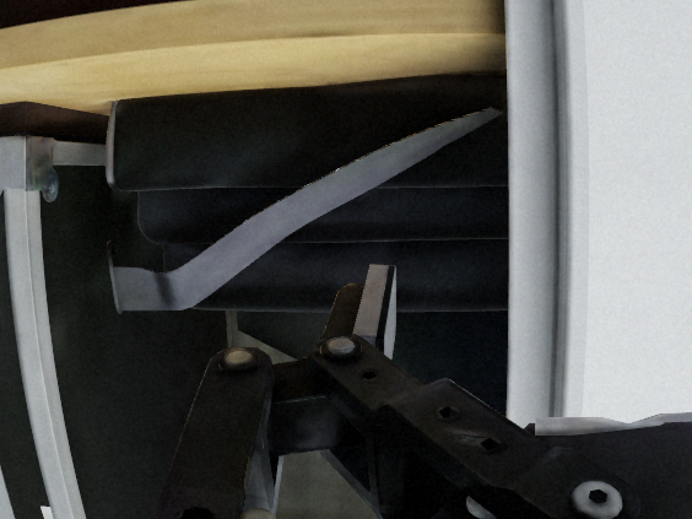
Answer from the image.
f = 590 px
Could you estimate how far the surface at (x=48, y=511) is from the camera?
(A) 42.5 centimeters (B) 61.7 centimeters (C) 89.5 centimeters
A
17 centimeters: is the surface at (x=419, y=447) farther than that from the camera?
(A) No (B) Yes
A
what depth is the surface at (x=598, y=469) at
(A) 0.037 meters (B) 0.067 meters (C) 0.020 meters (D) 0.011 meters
B
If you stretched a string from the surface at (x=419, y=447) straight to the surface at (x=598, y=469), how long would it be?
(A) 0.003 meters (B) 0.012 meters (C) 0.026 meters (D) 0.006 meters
C
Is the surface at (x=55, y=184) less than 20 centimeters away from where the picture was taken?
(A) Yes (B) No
B
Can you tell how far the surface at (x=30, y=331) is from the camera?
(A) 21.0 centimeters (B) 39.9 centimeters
B
